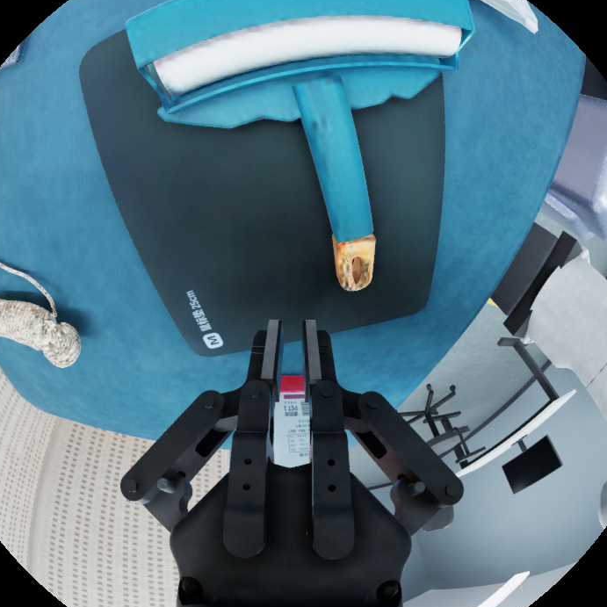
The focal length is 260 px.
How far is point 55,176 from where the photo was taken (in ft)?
0.383

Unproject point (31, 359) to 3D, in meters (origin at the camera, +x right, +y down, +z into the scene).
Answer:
(-0.380, 0.079, 0.217)

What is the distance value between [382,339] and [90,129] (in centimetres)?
33.0

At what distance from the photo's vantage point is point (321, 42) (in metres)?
0.079

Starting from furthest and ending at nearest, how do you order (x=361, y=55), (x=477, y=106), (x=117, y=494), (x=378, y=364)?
(x=117, y=494)
(x=378, y=364)
(x=477, y=106)
(x=361, y=55)

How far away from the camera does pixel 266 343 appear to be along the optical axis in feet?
0.395

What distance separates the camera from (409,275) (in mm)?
226

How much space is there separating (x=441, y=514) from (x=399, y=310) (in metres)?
1.900

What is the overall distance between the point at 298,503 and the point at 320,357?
0.215 ft

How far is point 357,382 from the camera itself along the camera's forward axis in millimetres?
327

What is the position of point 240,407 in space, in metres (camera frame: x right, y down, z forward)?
(-0.024, 0.040, 0.095)

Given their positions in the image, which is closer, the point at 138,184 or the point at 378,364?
the point at 138,184

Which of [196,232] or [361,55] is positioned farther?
[196,232]

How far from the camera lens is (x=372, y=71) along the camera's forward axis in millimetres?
101

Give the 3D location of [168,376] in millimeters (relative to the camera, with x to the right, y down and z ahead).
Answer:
(-156, 84, 267)

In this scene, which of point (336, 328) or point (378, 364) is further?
point (378, 364)

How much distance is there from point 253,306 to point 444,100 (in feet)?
0.744

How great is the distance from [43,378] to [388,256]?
1.593ft

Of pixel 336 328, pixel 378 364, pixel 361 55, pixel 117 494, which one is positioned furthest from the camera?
pixel 117 494

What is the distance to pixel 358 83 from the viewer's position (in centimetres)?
10.6

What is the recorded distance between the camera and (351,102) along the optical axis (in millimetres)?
113

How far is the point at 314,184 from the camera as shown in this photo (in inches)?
6.48

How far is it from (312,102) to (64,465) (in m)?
0.916
